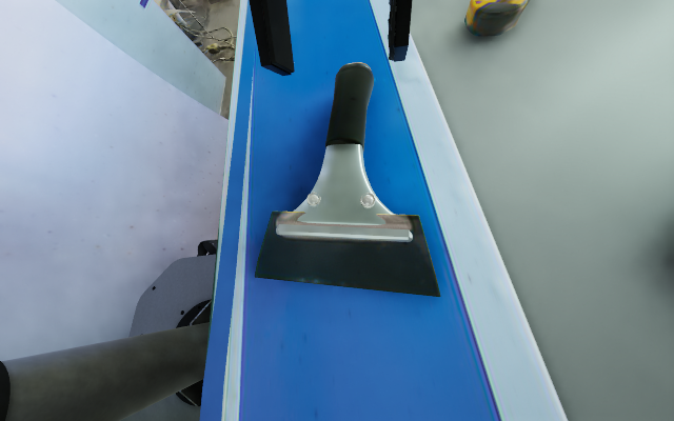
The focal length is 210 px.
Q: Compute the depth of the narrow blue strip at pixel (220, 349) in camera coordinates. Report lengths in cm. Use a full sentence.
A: Along the camera's viewing axis, the narrow blue strip at pixel (220, 349) is 14.3 centimeters out.
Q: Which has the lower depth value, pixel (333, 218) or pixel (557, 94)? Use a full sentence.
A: Between pixel (333, 218) and pixel (557, 94), the one that comes first in depth is pixel (333, 218).
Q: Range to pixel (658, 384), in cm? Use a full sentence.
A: The depth of pixel (658, 384) is 10.1 centimeters.
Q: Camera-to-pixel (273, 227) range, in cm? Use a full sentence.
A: In camera coordinates, pixel (273, 227) has a depth of 14.7 centimeters.
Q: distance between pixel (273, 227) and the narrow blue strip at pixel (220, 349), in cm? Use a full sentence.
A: Pixel (273, 227) and the narrow blue strip at pixel (220, 349) are 9.0 centimeters apart.
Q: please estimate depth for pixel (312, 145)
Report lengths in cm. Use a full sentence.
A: The depth at pixel (312, 145) is 18.7 centimeters.
